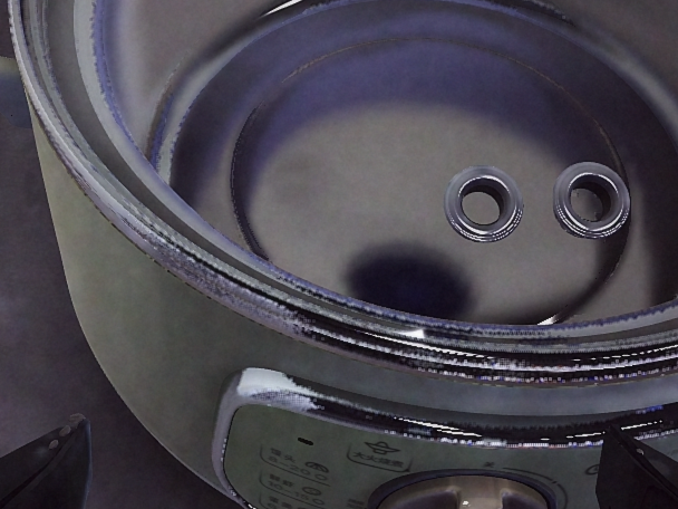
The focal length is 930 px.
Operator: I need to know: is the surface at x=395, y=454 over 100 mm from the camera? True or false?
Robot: True.
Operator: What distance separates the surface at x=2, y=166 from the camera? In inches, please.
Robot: 14.6 in.
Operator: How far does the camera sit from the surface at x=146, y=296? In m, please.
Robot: 0.209 m.
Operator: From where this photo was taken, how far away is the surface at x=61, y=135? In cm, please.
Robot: 20.1 cm.
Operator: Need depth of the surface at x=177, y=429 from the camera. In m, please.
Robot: 0.254 m.
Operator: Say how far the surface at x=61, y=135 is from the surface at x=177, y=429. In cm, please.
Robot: 9.2 cm.
